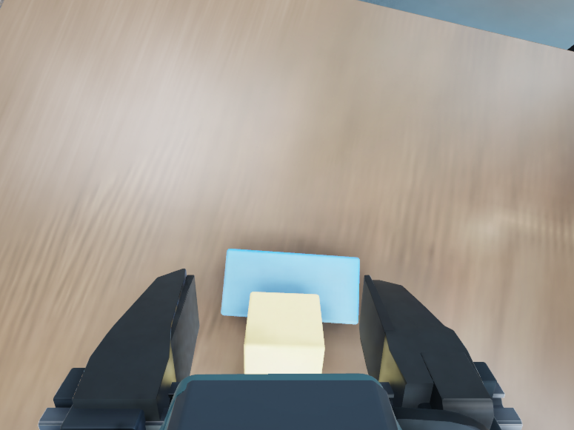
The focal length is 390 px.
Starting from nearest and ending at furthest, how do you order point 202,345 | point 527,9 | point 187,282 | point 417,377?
point 417,377 → point 187,282 → point 202,345 → point 527,9

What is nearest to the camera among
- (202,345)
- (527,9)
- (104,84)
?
(202,345)

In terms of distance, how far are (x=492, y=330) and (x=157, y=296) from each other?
175 millimetres

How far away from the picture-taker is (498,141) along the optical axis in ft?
0.73

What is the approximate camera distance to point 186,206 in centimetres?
21.0

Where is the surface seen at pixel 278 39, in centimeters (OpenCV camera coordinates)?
(-0.5, -10.5, 22.9)

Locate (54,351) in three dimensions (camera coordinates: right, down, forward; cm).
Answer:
(-11.6, 6.8, 19.5)

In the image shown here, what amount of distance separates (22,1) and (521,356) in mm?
345

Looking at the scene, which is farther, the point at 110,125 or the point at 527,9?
the point at 527,9

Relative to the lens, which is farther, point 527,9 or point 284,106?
point 527,9

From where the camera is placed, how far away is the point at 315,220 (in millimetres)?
211

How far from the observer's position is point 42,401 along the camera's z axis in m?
0.19

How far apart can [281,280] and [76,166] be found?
0.13 metres

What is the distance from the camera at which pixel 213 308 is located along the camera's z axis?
0.661 ft

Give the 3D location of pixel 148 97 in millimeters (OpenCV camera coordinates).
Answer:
(-80, -68, 220)

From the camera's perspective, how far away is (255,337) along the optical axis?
0.14m

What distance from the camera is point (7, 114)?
8.49 inches

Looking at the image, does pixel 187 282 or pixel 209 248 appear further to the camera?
pixel 209 248

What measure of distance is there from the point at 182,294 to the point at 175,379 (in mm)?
22

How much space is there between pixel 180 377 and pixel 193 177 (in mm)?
130

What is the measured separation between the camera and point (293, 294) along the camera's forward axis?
0.17 metres

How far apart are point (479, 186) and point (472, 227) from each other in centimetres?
2.4

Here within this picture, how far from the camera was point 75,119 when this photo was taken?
0.22 meters
